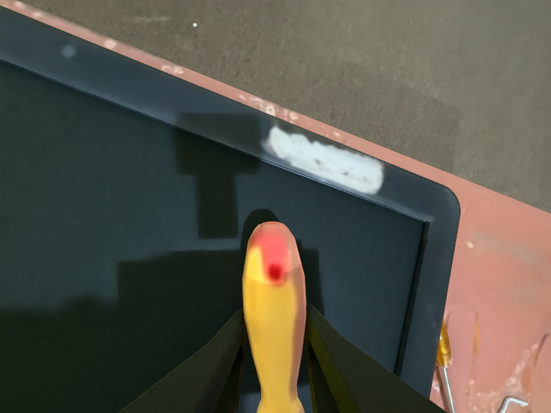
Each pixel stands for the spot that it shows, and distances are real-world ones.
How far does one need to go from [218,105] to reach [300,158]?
5.6 centimetres

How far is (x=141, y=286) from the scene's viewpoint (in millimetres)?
120

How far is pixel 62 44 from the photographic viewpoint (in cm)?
12.5

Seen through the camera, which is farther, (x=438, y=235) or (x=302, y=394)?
(x=438, y=235)

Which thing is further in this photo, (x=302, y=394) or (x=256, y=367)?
(x=302, y=394)

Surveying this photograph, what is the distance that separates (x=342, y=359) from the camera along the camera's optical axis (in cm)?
6.1

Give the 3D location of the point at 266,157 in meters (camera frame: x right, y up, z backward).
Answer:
(-0.005, 0.028, -0.136)

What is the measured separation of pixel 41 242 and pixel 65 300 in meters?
0.031

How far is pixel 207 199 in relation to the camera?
132 millimetres

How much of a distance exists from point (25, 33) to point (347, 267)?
0.707 feet

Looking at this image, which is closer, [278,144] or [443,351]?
[278,144]

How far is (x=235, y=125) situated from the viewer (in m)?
0.136

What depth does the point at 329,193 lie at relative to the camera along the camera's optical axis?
145 mm

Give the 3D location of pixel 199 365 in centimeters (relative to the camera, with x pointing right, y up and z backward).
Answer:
(-2.1, -4.3, -6.3)

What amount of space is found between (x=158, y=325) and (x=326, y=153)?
0.131 m

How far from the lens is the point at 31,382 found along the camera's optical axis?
0.350 feet

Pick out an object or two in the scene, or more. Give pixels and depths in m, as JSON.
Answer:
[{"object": "yellow screwdriver", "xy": [284, 297], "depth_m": 0.093}]

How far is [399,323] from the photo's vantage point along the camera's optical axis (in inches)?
5.56
